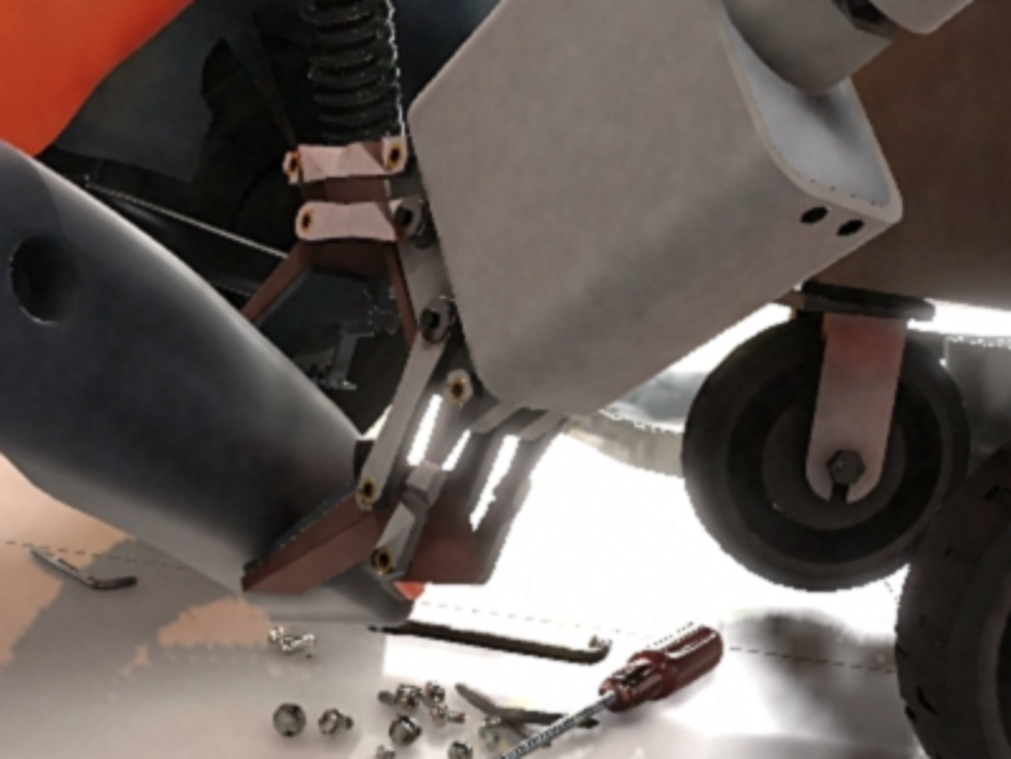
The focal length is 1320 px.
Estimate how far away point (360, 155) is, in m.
0.330
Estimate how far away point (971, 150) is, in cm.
40.7
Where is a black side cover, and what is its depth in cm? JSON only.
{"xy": [150, 385], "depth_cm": 28.8}
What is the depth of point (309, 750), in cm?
53.2
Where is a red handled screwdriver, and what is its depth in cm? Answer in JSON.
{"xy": [655, 671], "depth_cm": 60.9}
